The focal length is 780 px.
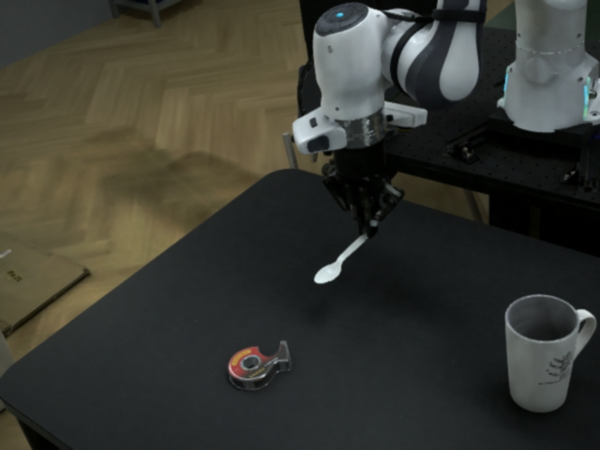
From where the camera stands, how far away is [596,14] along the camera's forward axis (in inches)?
75.01

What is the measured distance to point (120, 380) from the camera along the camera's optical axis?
3.686 feet

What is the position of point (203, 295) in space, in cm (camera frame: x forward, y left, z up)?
(125.5, 15.4, -11.3)

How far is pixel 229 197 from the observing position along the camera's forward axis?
2909 mm

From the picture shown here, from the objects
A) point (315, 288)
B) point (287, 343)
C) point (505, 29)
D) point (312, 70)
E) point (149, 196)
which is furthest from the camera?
point (149, 196)

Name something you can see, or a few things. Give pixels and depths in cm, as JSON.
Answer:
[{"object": "white mug", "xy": [549, 359], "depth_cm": 91.2}]

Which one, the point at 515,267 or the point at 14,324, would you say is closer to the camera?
the point at 515,267

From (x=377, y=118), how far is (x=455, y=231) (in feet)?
1.085

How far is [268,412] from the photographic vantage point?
1.035 meters

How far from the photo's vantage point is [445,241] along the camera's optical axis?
128.4 cm

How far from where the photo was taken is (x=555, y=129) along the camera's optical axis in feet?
4.418

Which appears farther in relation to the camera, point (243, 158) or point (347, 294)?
point (243, 158)

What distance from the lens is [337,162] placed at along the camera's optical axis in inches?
43.64

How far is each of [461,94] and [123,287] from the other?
64.7cm

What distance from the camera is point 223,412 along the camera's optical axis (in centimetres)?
104.7

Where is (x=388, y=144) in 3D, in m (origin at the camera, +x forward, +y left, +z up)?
(1.495, -0.169, 0.153)

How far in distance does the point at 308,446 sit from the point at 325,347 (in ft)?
0.576

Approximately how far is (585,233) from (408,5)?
939 mm
